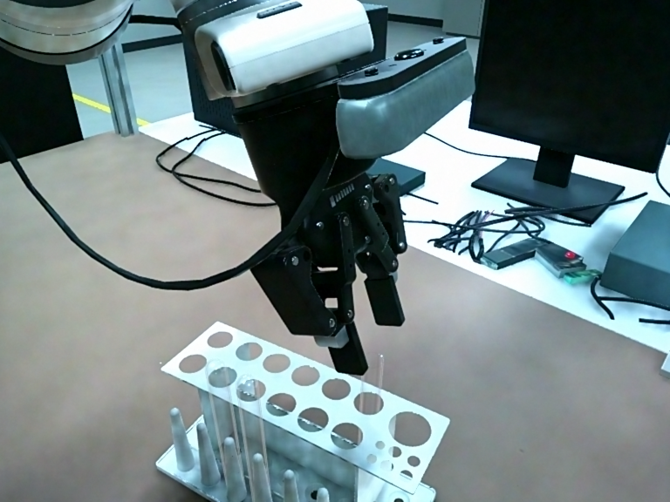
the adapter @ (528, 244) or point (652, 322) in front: point (652, 322)
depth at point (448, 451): 48.2 centimetres
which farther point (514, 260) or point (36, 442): point (514, 260)
